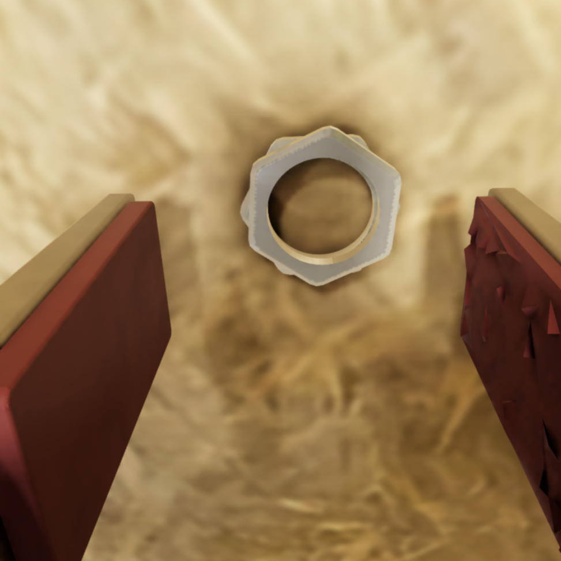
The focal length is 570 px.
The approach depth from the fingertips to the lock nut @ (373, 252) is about 2.0 cm.
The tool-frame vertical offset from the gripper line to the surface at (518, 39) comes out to 2.9 cm up.
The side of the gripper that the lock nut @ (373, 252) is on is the right.
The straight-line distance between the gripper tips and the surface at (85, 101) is 5.1 cm.
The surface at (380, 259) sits 2.5 cm from the gripper's fingertips.
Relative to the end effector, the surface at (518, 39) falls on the right.
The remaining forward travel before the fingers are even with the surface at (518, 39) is 2.8 cm.
